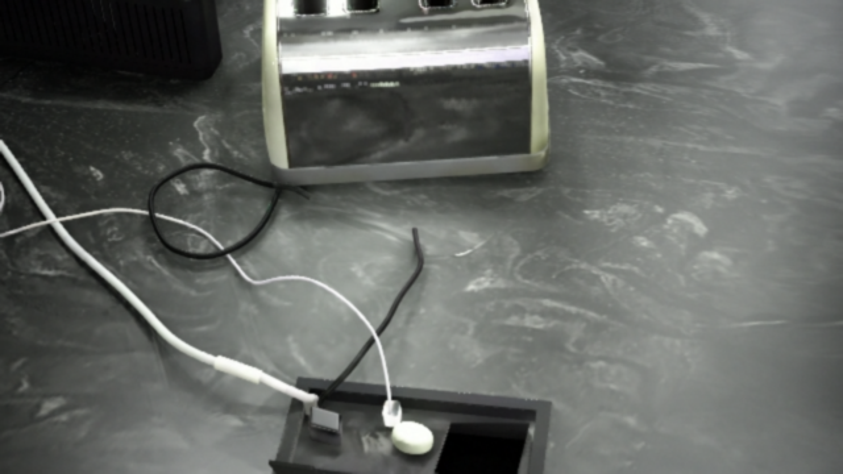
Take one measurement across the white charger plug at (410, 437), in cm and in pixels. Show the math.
Actual span ≈ 3.5 cm
Edges: (392, 434), (433, 442)
Span in pixels = √((433 - 392)² + (442 - 434)²) = 42 px
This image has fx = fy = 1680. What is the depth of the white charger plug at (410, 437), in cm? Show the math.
Depth = focal length × actual span / span in pixels = 1680 × 3.5 / 42 = 140.0 cm
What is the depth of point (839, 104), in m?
1.750
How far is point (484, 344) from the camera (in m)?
1.512
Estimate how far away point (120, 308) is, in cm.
155.6
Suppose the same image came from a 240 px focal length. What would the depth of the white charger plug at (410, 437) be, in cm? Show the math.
Depth = focal length × actual span / span in pixels = 240 × 3.5 / 42 = 20.0 cm
